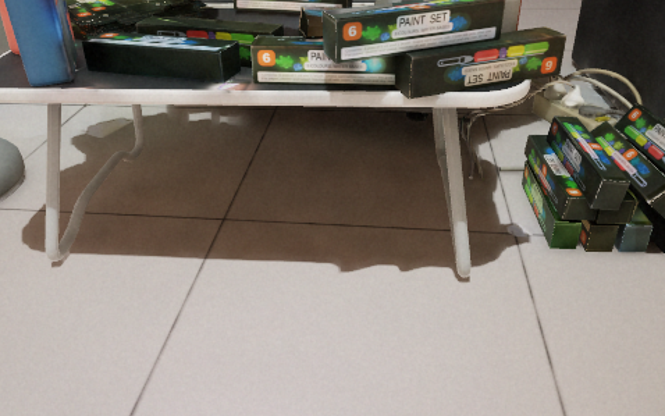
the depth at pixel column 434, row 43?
574 mm

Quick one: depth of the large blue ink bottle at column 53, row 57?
615 mm

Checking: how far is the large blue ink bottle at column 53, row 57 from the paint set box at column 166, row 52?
118 mm

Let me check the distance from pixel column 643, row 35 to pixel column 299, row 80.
736 mm

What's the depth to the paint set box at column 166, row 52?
623 mm

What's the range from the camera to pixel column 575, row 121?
865 mm

